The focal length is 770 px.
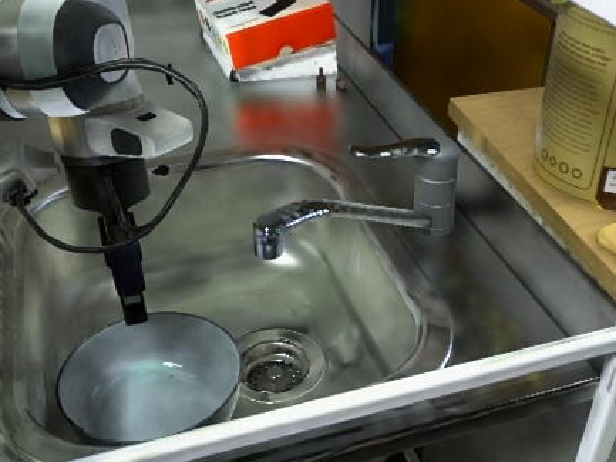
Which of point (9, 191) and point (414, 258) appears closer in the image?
point (9, 191)

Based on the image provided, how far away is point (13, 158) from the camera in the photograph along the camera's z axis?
2.309 ft

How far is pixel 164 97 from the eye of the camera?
109.2 cm

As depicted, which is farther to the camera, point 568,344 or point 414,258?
point 414,258

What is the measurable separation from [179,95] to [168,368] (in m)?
0.425

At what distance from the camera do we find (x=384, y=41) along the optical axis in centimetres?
166.5

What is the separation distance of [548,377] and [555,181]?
300mm

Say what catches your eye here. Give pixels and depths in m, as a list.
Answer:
- tap (437, 178): 0.764 m
- sink strainer (269, 361): 0.906 m

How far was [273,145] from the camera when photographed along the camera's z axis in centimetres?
96.7

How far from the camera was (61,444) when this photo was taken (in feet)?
1.920

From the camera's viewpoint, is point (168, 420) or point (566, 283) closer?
point (566, 283)

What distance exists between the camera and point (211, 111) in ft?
3.459

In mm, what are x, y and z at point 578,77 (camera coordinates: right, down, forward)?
(283, -160, 783)

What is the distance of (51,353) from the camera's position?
827 millimetres

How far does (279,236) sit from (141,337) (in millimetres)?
313

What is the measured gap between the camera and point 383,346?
2.644ft

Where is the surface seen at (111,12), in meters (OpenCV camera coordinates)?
(-0.163, -0.183, 0.660)

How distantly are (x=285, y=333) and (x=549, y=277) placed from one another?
0.341 meters
